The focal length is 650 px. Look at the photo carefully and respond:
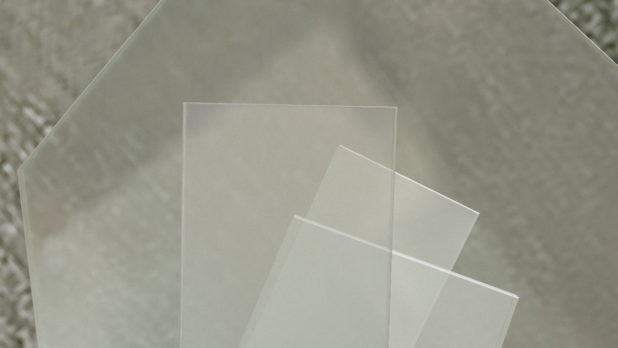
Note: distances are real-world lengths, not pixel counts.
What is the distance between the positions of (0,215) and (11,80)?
0.03 metres

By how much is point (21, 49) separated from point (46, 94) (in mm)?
11

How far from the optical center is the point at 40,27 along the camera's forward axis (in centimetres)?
13.9

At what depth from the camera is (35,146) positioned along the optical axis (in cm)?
14.1

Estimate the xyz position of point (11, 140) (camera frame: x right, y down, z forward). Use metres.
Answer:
(-0.065, -0.007, 0.141)

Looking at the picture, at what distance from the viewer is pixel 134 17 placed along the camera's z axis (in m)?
0.14

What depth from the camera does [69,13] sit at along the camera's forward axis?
0.455ft

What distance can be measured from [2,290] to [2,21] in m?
0.06

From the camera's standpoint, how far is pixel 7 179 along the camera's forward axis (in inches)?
5.57

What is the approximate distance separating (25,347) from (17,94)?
56 millimetres

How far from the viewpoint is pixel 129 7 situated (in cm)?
13.8

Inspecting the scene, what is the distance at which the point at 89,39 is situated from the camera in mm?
139

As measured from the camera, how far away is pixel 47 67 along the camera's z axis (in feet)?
0.46

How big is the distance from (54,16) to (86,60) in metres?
0.01

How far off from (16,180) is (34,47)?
2.9 cm

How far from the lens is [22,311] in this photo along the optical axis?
0.473ft

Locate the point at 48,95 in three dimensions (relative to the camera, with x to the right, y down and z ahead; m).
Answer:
(-0.056, -0.017, 0.140)

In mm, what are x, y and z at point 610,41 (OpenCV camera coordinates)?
(65, -28, 139)
